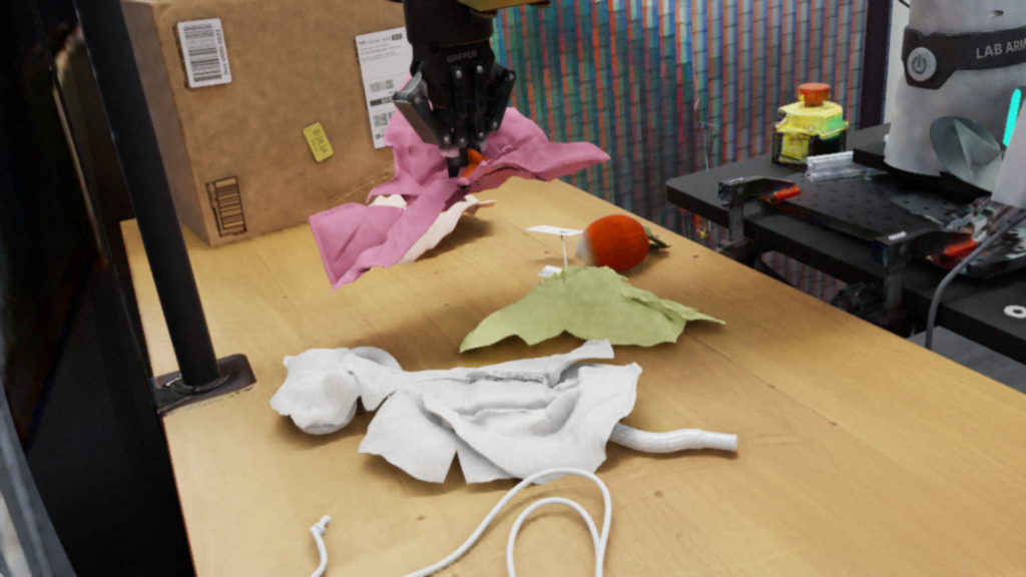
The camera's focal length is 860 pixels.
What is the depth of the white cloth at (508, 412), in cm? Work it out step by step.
Physical size ≈ 26.4 cm
Edges: (292, 419), (633, 408)
Apparent size = √((633 - 292)² + (419 - 408)²) = 341 px
Distance = focal length × physical size / apparent size = 860 × 26.4 / 341 = 66.6 cm
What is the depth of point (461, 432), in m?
0.60
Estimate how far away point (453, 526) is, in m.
0.57
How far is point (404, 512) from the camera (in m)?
0.59
